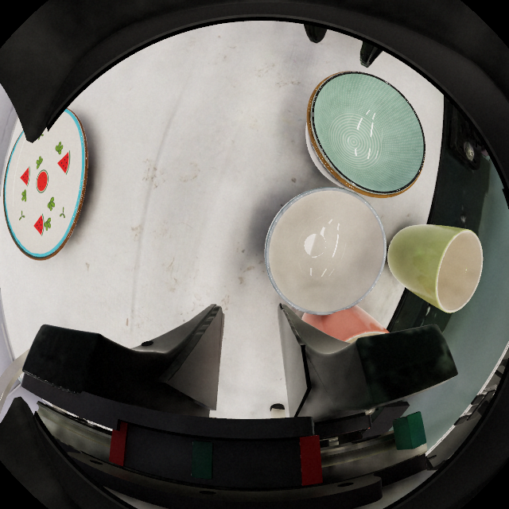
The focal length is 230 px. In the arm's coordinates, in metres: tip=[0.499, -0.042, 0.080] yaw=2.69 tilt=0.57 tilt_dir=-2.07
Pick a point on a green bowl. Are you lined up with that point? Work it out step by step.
Green bowl: pixel (312, 140)
Going straight down, the gripper lands at: (249, 263)
Gap right in the image ~ 0.054 m
Gap up in the image ~ 0.112 m
Image right, in the arm's axes = (cos(yaw), sin(yaw)) = (cos(2.69), sin(2.69)) = (-0.900, 0.436)
Image up, in the arm's axes = (-sin(yaw), cos(yaw)) = (-0.436, -0.900)
Move = gap right * image right + gap up * image up = 0.054 * (-0.900, 0.436) + 0.112 * (-0.436, -0.900) = (-0.097, -0.077) m
Goal = tip + move = (0.499, -0.042) + (-0.097, -0.077) = (0.402, -0.119) m
Distance to move = sqrt((-0.097)**2 + (-0.077)**2) = 0.124 m
Lined up (within 0.02 m)? 0.124 >= 0.02, so no
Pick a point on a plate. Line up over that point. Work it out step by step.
Plate: pixel (65, 242)
Going straight down, the gripper lands at: (249, 263)
Gap right in the image ~ -0.224 m
Gap up in the image ~ 0.042 m
Image right, in the arm's axes = (cos(yaw), sin(yaw)) = (cos(2.69), sin(2.69)) = (-0.900, 0.436)
Image up, in the arm's axes = (-sin(yaw), cos(yaw)) = (-0.436, -0.900)
Move = gap right * image right + gap up * image up = -0.224 * (-0.900, 0.436) + 0.042 * (-0.436, -0.900) = (0.183, -0.135) m
Goal = tip + move = (0.499, -0.042) + (0.183, -0.135) = (0.682, -0.177) m
Distance to move = sqrt(0.183**2 + (-0.135)**2) = 0.227 m
Already lined up (within 0.02 m)? 0.227 >= 0.02, so no
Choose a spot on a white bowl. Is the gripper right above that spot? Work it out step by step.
White bowl: pixel (341, 261)
Going straight down, the gripper lands at: (249, 263)
Gap right in the image ~ 0.100 m
Gap up in the image ~ 0.001 m
Image right, in the arm's axes = (cos(yaw), sin(yaw)) = (cos(2.69), sin(2.69)) = (-0.900, 0.436)
Image up, in the arm's axes = (-sin(yaw), cos(yaw)) = (-0.436, -0.900)
Move = gap right * image right + gap up * image up = 0.100 * (-0.900, 0.436) + 0.001 * (-0.436, -0.900) = (-0.090, 0.043) m
Goal = tip + move = (0.499, -0.042) + (-0.090, 0.043) = (0.409, 0.001) m
Distance to move = sqrt((-0.090)**2 + 0.043**2) = 0.100 m
Lined up (within 0.02 m)? 0.100 >= 0.02, so no
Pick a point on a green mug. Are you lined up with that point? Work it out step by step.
Green mug: pixel (448, 256)
Going straight down, the gripper lands at: (249, 263)
Gap right in the image ~ 0.235 m
Gap up in the image ~ 0.007 m
Image right, in the arm's axes = (cos(yaw), sin(yaw)) = (cos(2.69), sin(2.69)) = (-0.900, 0.436)
Image up, in the arm's axes = (-sin(yaw), cos(yaw)) = (-0.436, -0.900)
Move = gap right * image right + gap up * image up = 0.235 * (-0.900, 0.436) + 0.007 * (-0.436, -0.900) = (-0.215, 0.096) m
Goal = tip + move = (0.499, -0.042) + (-0.215, 0.096) = (0.284, 0.054) m
Distance to move = sqrt((-0.215)**2 + 0.096**2) = 0.235 m
Lined up (within 0.02 m)? 0.235 >= 0.02, so no
